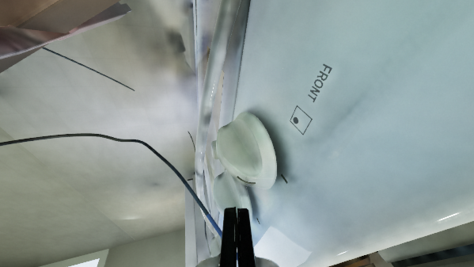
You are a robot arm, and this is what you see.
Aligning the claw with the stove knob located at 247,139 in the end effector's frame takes 0.7 centimeters to the right and 4.8 centimeters up.
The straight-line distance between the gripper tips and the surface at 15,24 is 15.4 centimeters.
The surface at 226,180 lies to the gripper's left.
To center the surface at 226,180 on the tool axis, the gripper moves 1.0 centimeters to the left and 1.9 centimeters down.
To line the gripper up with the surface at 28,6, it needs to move 9.6 centimeters to the left.
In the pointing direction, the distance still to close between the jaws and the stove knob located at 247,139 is 1.9 centimeters.
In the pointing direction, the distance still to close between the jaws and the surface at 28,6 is 0.9 centimeters.
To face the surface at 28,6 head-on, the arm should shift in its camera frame up.
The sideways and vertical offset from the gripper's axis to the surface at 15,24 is 10.5 centimeters to the left and 11.2 centimeters up.
